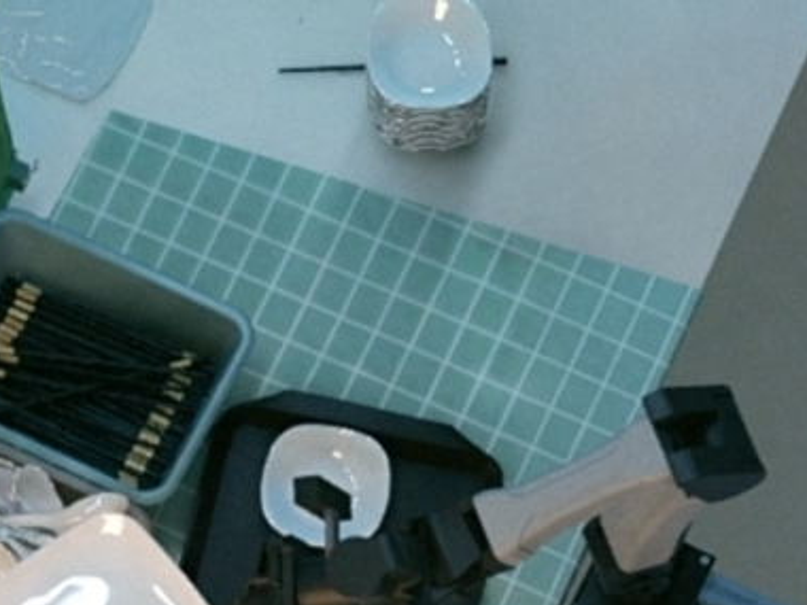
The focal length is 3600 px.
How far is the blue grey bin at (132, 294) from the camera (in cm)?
376.3
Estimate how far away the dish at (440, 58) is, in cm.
365.8
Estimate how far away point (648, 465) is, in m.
3.207
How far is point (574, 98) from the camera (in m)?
3.788
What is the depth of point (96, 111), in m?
3.765
